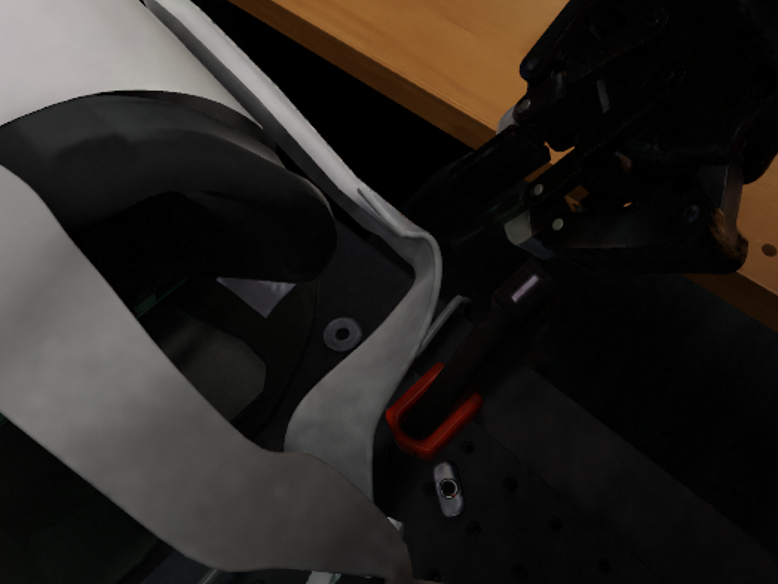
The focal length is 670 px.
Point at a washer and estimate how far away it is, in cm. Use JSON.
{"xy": [331, 345], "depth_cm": 35.0}
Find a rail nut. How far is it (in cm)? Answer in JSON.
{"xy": [456, 500], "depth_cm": 29.5}
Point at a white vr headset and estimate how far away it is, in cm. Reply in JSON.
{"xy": [76, 127], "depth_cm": 16.3}
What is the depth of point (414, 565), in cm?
28.3
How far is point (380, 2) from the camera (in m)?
0.494
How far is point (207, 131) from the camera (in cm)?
18.1
